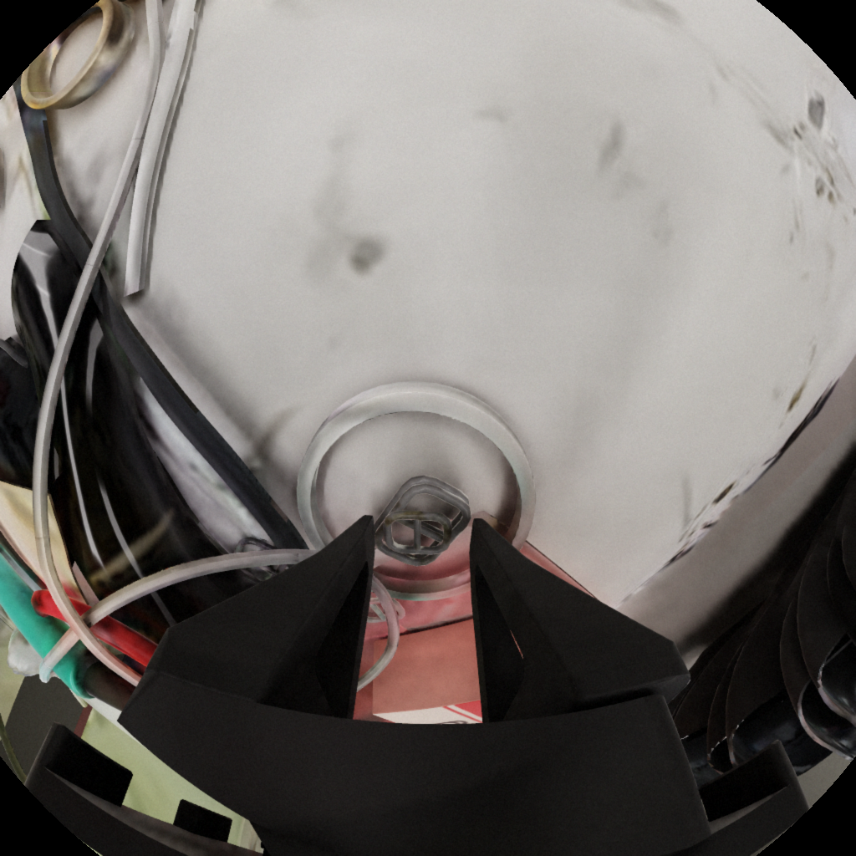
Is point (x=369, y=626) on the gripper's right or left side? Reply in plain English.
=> Left, that's it.
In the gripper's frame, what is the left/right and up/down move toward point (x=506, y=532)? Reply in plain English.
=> The sideways and vertical offset from the gripper's axis to point (x=506, y=532) is 0.030 meters to the right and 0.011 meters down.
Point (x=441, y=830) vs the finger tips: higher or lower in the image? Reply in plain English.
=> In the image, point (x=441, y=830) appears lower than the finger tips.
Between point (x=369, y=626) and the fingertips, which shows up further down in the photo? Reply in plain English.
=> Point (x=369, y=626) is further down in the photo.
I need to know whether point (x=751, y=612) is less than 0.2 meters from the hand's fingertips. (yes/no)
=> no
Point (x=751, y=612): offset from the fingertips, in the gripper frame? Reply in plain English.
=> The TCP reaches point (x=751, y=612) after a tool-frame translation of 0.266 meters to the right, 0.140 meters down and 0.027 meters forward.
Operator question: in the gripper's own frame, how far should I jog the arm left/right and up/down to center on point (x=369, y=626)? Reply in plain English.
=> Shift 0.028 meters to the left and 0.087 meters down.
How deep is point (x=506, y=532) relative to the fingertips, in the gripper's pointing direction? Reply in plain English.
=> 0.013 meters forward.
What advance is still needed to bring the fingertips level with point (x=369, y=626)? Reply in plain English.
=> Close to 0.025 meters.
